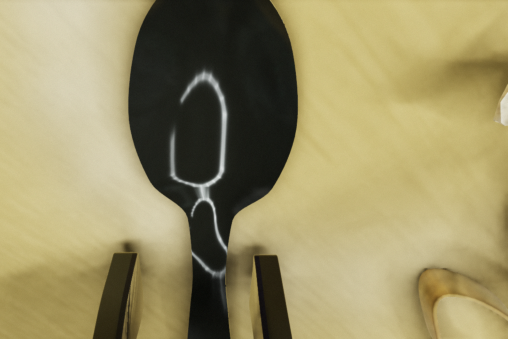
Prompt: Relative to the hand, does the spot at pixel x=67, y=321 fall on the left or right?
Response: left

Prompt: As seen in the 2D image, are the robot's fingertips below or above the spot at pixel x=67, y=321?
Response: above

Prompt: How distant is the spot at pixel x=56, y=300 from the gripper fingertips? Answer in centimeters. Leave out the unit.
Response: 4.9

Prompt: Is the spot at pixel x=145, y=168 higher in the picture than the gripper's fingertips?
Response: yes

